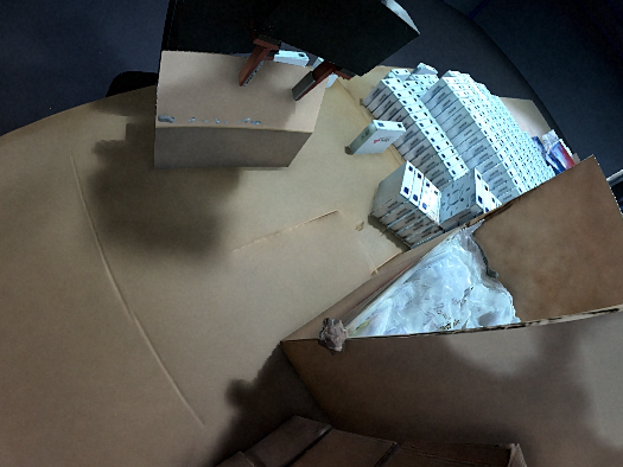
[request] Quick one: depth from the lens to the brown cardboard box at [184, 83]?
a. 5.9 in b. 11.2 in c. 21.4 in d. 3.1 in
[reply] b. 11.2 in
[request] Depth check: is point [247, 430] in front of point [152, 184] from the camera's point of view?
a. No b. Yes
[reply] b. Yes
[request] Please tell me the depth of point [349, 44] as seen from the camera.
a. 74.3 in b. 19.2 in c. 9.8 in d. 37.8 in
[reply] c. 9.8 in
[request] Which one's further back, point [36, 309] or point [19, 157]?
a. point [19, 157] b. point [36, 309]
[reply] a. point [19, 157]
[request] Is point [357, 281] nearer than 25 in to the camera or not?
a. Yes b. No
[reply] a. Yes
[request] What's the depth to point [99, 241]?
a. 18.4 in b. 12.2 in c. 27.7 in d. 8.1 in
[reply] b. 12.2 in
